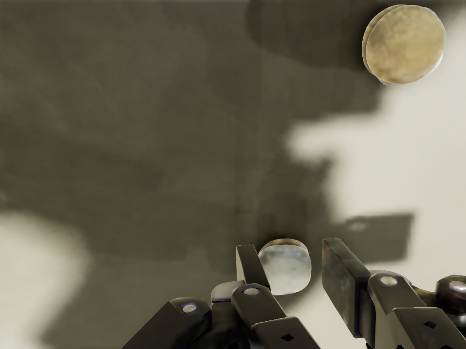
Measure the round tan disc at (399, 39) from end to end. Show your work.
Physical span ≈ 2.3 cm
Endpoints: (379, 19), (430, 70)
Span in pixels = sqrt((430 - 379)^2 + (70 - 19)^2) = 72 px
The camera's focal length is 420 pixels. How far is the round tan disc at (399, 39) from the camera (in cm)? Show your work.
Distance = focal length * physical span / span in pixels = 420 * 2.3 / 72 = 13.4 cm
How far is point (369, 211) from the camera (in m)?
0.18
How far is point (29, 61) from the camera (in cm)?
14.1
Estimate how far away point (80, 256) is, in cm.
17.8
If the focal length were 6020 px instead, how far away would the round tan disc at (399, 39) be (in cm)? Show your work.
Distance = focal length * physical span / span in pixels = 6020 * 2.3 / 72 = 192.3 cm
